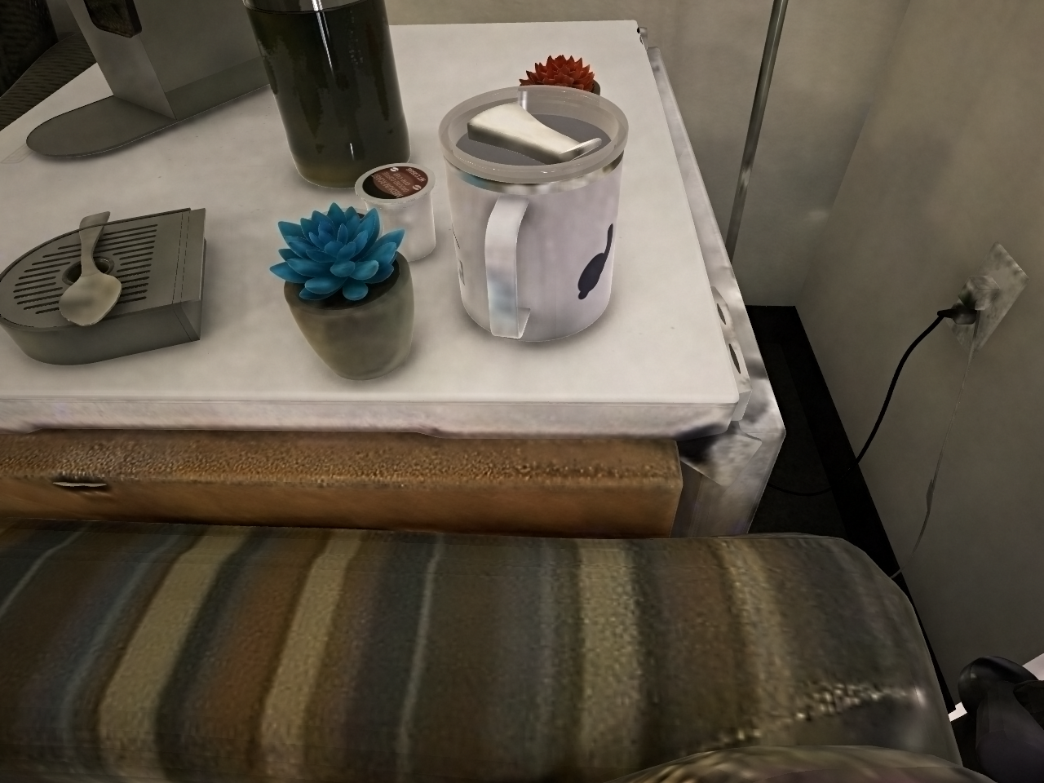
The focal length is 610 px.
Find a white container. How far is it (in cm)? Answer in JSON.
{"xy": [538, 232], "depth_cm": 28.3}
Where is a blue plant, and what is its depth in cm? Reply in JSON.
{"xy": [339, 286], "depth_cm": 28.5}
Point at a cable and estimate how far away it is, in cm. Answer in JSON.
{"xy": [853, 465], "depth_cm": 87.5}
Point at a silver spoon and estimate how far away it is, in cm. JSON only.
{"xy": [95, 301], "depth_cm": 33.6}
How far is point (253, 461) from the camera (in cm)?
33.6
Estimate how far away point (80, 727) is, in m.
0.263
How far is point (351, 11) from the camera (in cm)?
38.2
